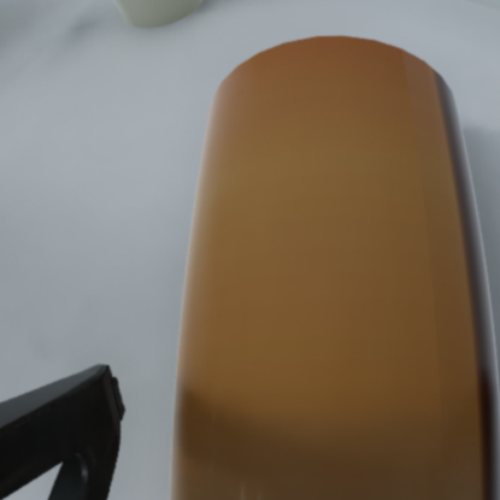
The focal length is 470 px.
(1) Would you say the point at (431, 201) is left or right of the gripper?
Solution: Right.
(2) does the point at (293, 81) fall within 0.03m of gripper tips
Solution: No.
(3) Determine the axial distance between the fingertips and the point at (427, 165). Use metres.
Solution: About 0.013m.
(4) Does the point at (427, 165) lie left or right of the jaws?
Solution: Right.
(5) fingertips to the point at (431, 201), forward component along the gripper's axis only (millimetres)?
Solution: About 7mm.
